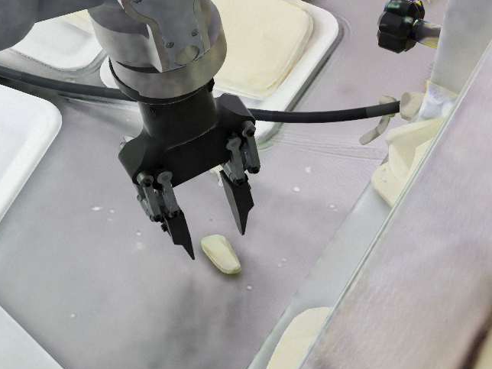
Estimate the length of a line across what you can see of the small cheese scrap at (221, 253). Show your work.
Actual size ~ 1.8 cm
Edges: (212, 261), (231, 246)
Apparent size = sqrt((231 - 212)**2 + (261 - 246)**2) = 24 px
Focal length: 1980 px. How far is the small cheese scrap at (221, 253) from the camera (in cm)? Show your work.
Distance from the camera = focal length * actual size / apparent size = 1980 * 1.8 / 24 = 148.5 cm
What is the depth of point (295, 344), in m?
1.197
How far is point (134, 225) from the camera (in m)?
1.443
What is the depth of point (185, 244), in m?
1.383
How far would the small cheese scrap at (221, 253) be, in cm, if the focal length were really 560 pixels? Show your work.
Distance from the camera = focal length * actual size / apparent size = 560 * 1.8 / 24 = 42.0 cm
